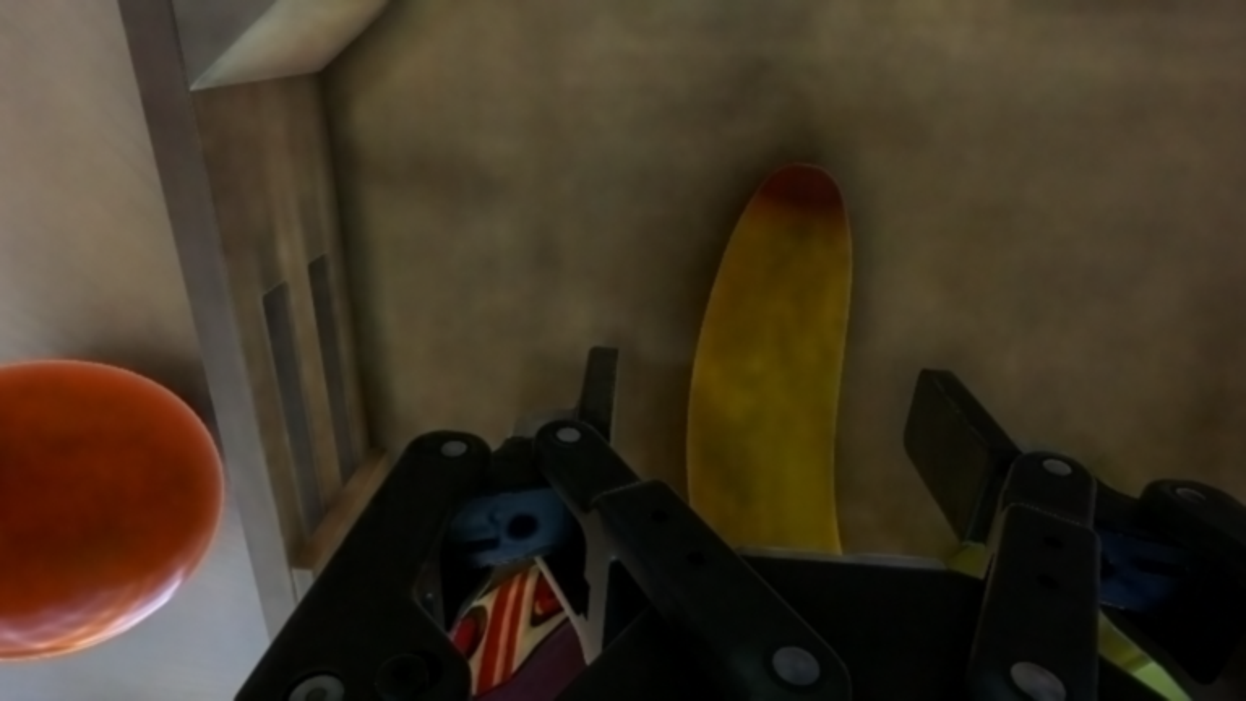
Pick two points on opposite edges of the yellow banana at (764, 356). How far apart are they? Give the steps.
Physical size ≈ 3.2 cm
Edges: (696, 354), (841, 360)
Size in pixels = √((841 − 696)² + (360 − 354)²) = 145 px
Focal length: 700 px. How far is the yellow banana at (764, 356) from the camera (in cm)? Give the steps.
Distance = focal length × physical size / size in pixels = 700 × 3.2 / 145 = 15.4 cm
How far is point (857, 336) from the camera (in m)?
0.18
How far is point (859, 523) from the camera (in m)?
0.20
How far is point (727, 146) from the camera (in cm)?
16.2
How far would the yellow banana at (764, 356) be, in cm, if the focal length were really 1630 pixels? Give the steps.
Distance = focal length × physical size / size in pixels = 1630 × 3.2 / 145 = 36.0 cm
